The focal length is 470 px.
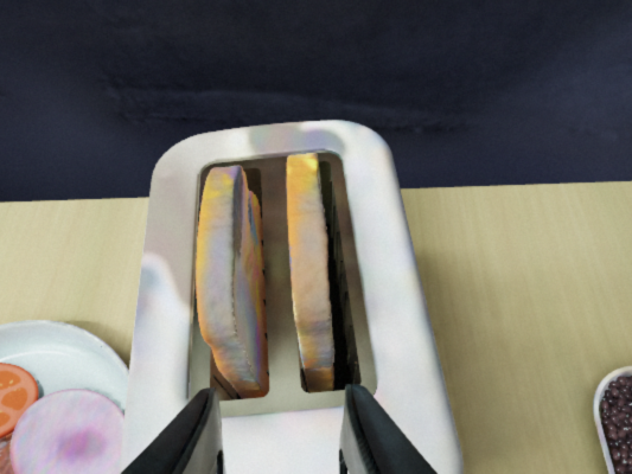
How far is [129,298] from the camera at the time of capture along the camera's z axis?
39.0cm

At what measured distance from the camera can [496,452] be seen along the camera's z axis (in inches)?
12.68

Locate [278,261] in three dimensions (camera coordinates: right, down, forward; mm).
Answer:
(-18, 12, 221)

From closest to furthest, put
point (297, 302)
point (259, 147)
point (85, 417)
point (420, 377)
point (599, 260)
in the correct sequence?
1. point (297, 302)
2. point (420, 377)
3. point (259, 147)
4. point (85, 417)
5. point (599, 260)

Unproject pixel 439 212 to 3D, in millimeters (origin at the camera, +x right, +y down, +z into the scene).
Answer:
(110, -22, 423)

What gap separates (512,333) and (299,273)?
0.862 feet

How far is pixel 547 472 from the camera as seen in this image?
1.034 ft

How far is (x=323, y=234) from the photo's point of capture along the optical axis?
165 millimetres

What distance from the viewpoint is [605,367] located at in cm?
34.9

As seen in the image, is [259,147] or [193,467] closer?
[193,467]

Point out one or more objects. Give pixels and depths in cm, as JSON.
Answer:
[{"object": "bread slice", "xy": [321, 377], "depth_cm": 21.8}]

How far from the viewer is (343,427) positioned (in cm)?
8.8

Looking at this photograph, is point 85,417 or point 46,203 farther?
point 46,203

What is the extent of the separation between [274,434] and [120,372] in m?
0.212

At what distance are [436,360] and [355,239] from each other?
2.58 inches

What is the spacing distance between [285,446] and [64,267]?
318 mm

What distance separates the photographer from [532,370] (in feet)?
1.147

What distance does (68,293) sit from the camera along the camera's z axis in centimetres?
39.4
